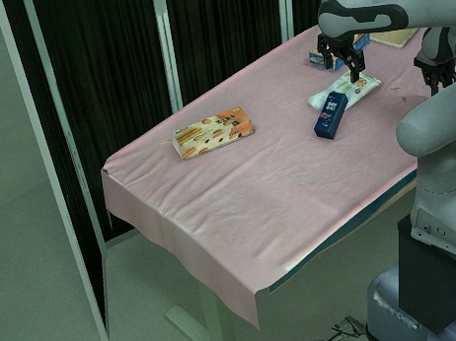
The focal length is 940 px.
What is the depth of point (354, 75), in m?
2.410
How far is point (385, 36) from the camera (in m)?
3.118
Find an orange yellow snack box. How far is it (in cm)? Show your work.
Position in the image: (236, 126)
Edge pixels: (174, 147), (249, 117)
Span in the image = √((249 - 174)² + (147 - 117)²) = 81 px
Real span ≈ 24.0 cm
Depth = focal length · real span / span in the image = 940 · 24.0 / 81 = 278.5 cm
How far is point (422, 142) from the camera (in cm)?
214.8
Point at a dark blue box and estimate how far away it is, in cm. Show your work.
Position in the image: (337, 101)
Edge pixels: (321, 111), (340, 119)
Span in the image = √((340 - 321)² + (119 - 111)²) = 21 px
Real span ≈ 6.0 cm
Depth = focal length · real span / span in the image = 940 · 6.0 / 21 = 268.6 cm
